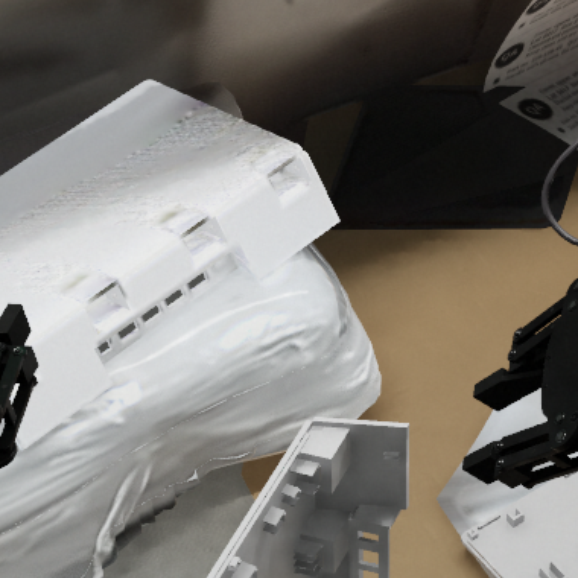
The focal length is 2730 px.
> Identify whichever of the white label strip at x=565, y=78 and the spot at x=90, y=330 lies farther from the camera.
The white label strip at x=565, y=78
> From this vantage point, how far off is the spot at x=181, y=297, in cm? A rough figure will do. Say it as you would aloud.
One hundred forty-one centimetres
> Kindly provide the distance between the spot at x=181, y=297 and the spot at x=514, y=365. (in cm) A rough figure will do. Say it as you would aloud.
Twenty-six centimetres
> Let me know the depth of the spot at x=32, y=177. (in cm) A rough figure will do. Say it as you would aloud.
One hundred forty-seven centimetres
